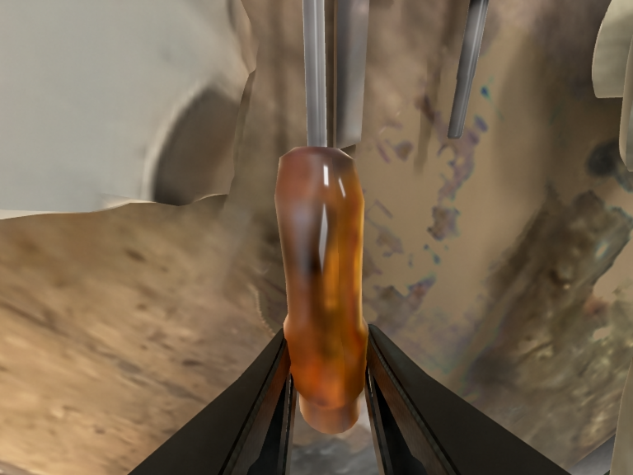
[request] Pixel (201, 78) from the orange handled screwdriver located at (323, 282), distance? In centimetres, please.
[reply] About 6.6 centimetres
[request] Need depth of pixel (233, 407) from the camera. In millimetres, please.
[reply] About 49 millimetres
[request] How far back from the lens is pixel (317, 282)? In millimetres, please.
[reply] About 69 millimetres
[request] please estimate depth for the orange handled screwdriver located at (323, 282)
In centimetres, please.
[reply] About 6.9 centimetres
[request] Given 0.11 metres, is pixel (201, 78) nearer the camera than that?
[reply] Yes
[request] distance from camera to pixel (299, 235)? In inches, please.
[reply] About 2.6 inches
